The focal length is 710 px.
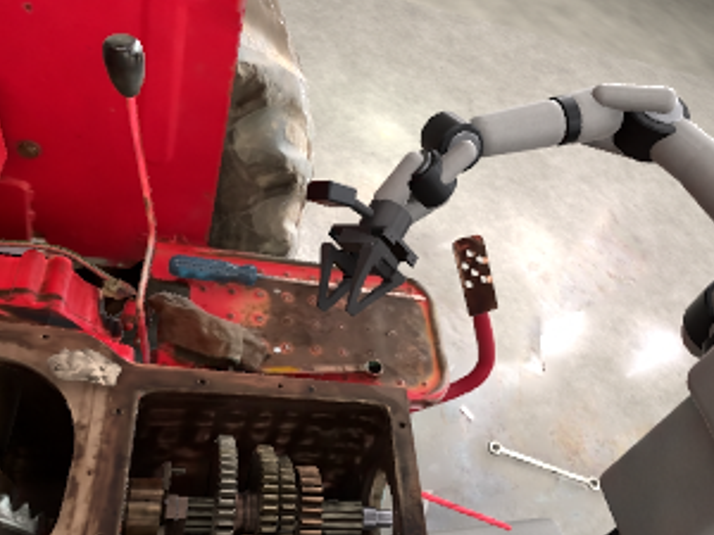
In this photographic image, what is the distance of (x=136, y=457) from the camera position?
1.015m

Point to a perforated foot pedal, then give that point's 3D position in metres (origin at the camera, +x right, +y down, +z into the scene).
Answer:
(477, 298), at (0.176, 0.045, 1.029)

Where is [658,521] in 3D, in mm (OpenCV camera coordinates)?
(429, 363, 977)

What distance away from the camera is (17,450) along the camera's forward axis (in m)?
1.064

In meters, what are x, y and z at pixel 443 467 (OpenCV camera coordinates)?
(0.240, 0.549, 1.932)

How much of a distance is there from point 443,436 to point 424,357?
0.984 meters

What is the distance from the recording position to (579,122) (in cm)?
90.6

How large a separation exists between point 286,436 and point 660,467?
0.532 m

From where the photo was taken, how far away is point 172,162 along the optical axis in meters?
1.021

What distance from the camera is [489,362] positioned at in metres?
1.130

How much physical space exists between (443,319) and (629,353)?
695mm

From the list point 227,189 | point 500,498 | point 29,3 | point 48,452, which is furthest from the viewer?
point 500,498

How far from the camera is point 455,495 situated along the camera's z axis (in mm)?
1882

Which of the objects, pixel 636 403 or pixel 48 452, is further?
pixel 636 403

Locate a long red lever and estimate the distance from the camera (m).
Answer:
(122,51), 0.737 m

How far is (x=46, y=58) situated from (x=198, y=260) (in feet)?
1.053

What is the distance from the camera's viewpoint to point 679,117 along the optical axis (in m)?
0.907

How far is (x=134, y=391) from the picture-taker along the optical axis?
0.860 m

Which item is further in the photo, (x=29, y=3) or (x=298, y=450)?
(x=298, y=450)
